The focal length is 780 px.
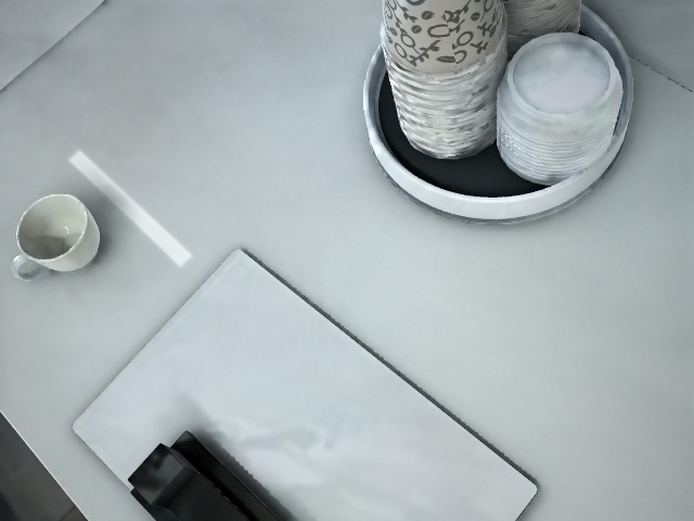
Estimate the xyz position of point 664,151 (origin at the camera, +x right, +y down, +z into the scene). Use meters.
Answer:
(0.259, -0.089, 0.637)

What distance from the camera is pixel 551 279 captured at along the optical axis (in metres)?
0.609

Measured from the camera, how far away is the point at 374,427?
58.0cm

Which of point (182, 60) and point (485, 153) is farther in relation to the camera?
point (182, 60)

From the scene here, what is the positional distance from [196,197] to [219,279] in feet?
0.292

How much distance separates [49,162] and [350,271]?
0.318m

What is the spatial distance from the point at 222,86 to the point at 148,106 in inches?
2.95

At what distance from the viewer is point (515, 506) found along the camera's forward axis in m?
0.542

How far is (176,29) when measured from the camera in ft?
2.552

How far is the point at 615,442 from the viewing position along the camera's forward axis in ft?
1.816

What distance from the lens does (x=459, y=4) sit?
48.8 cm

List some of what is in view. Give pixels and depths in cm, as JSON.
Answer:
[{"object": "round white tray", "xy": [428, 186], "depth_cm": 61.6}, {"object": "white teacup", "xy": [65, 218], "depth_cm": 68.7}]

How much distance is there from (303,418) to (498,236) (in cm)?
21.3

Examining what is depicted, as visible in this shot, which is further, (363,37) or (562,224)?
(363,37)

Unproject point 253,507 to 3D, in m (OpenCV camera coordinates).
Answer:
(-0.067, 0.176, 0.557)

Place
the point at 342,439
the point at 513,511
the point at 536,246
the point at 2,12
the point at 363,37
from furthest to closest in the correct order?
the point at 2,12 > the point at 363,37 > the point at 536,246 > the point at 342,439 > the point at 513,511

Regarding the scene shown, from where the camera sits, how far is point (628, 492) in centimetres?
53.9

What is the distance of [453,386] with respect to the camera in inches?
23.17
